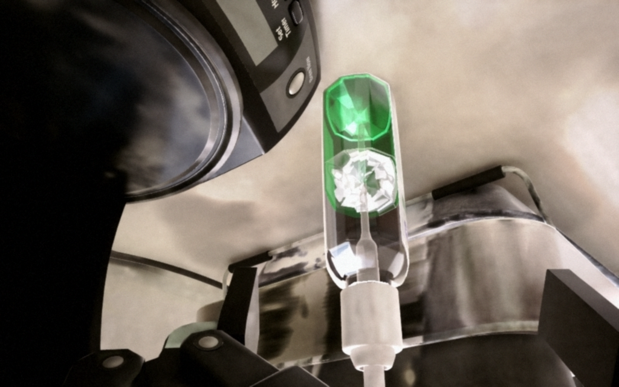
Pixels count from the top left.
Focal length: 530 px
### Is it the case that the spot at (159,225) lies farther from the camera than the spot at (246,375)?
yes

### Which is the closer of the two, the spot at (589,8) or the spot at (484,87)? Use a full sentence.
Measured from the camera, the closer of the spot at (589,8) and the spot at (484,87) is the spot at (589,8).

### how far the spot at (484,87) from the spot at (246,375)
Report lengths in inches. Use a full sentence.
Measured in 3D, the distance from the spot at (484,87) to the spot at (246,375) is 9.3 in.

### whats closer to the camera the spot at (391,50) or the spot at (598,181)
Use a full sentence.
Of the spot at (391,50) and the spot at (598,181), nearest the camera position is the spot at (391,50).

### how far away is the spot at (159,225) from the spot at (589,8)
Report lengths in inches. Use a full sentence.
Measured in 3D, the distance from the spot at (589,8) to the spot at (159,225) is 13.4 in.

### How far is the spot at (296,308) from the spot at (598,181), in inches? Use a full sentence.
The spot at (296,308) and the spot at (598,181) sit about 9.2 in from each other.

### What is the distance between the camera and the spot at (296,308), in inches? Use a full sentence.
In this image, the depth of the spot at (296,308) is roughly 14.8 in.

